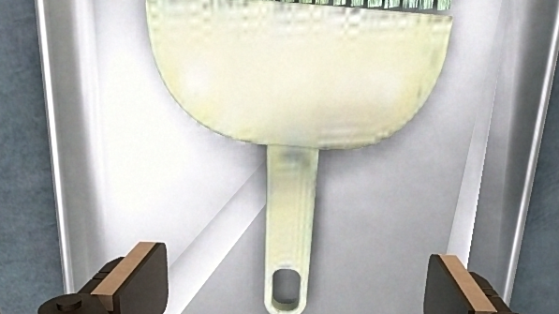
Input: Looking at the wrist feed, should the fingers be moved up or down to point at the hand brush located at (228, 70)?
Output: To line up on the hand brush located at (228, 70), the camera view shows the gripper should go up.
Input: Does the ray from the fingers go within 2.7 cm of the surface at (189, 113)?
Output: nope
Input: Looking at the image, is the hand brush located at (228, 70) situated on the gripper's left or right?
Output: To grasp the hand brush located at (228, 70), the jaws have to slide left.
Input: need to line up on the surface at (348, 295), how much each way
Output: Pointing the fingers straight at the surface at (348, 295) calls for a shift of 2.3 cm to the right and 4.8 cm down.
